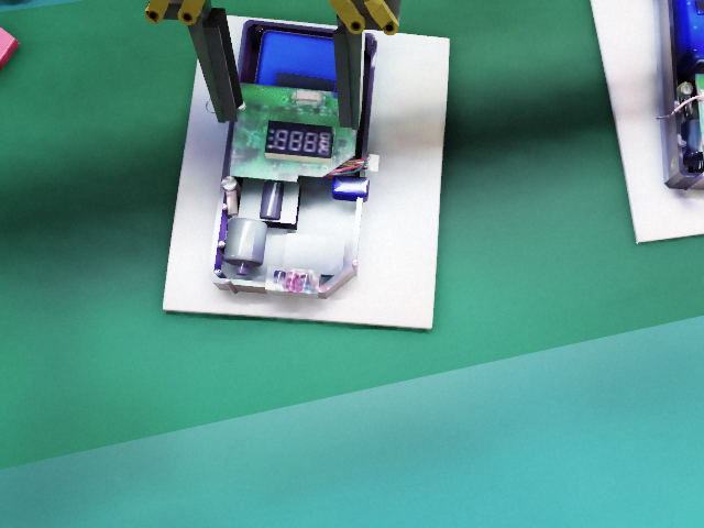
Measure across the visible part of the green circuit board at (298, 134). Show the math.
Real size ≈ 8.4 cm
Opposite edges: (234, 129), (356, 140)
Size in pixels = √((356 - 234)² + (140 - 129)²) = 122 px
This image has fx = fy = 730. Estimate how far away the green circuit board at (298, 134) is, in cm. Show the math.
Distance = focal length × real size / size in pixels = 730 × 8.4 / 122 = 50.3 cm
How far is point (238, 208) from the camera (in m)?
0.532
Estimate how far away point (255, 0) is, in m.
0.581
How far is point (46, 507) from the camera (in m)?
0.487
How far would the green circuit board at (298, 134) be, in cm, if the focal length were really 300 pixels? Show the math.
Distance = focal length × real size / size in pixels = 300 × 8.4 / 122 = 20.7 cm
